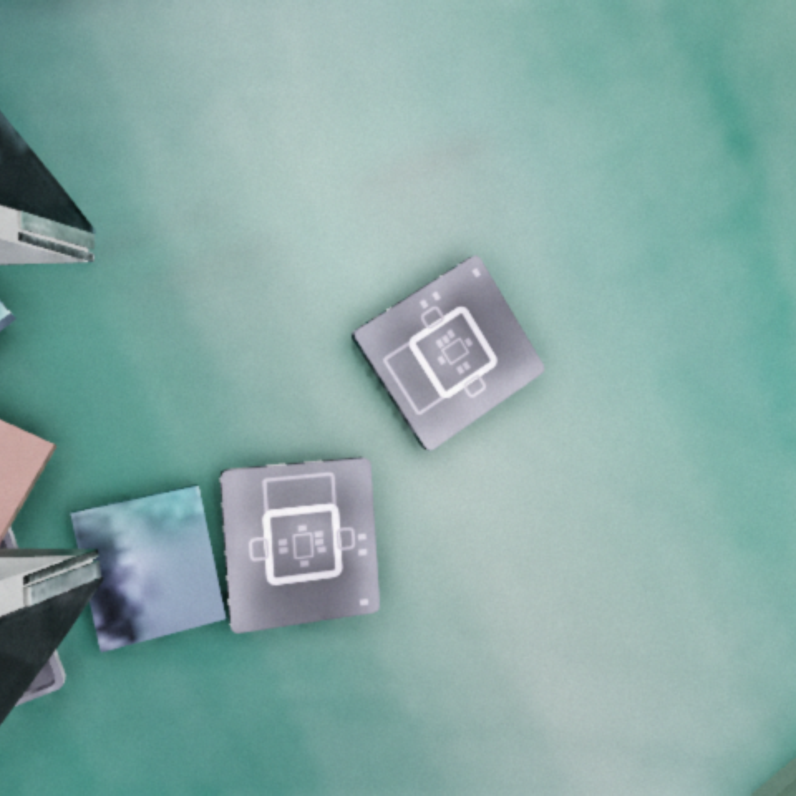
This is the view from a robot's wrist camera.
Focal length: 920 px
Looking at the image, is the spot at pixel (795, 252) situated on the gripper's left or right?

Right.

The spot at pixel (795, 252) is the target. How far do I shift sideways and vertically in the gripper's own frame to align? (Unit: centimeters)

It's 16.1 centimeters right and 4.5 centimeters up in the gripper's frame.

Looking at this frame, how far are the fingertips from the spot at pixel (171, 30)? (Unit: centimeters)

Roughly 10.6 centimeters.

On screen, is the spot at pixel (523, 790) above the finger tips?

No.

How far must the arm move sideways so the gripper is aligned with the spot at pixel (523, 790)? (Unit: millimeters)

Close to 80 millimeters right.

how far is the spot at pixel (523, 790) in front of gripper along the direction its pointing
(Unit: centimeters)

Something like 9.9 centimeters.

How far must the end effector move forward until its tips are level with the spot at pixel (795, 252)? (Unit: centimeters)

Around 13.7 centimeters to go.

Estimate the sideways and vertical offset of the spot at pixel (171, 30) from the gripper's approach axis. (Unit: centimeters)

To center the spot at pixel (171, 30) on the tool axis, the gripper moves 0.1 centimeters left and 8.8 centimeters up.

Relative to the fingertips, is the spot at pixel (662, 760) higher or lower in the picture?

In the picture, the spot at pixel (662, 760) appears lower than the fingertips.

